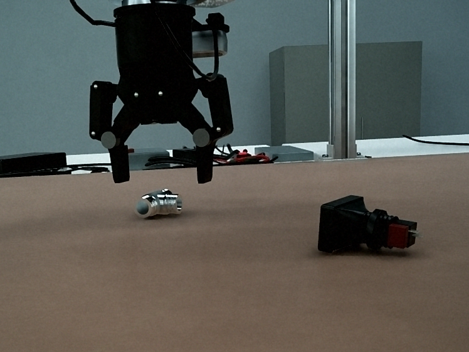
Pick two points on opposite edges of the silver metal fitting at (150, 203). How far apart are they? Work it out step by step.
True size ≈ 5.2 cm
Edges: (133, 205), (182, 200)
Size in pixels = √((182 − 133)² + (205 − 200)²) = 49 px
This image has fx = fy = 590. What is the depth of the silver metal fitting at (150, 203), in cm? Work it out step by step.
Depth = focal length × true size ÷ size in pixels = 590 × 5.2 ÷ 49 = 62.6 cm
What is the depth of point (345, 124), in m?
1.07
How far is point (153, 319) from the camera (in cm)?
30.7
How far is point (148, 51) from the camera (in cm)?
54.3
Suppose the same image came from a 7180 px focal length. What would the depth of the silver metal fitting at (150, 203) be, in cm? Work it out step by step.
Depth = focal length × true size ÷ size in pixels = 7180 × 5.2 ÷ 49 = 762.0 cm
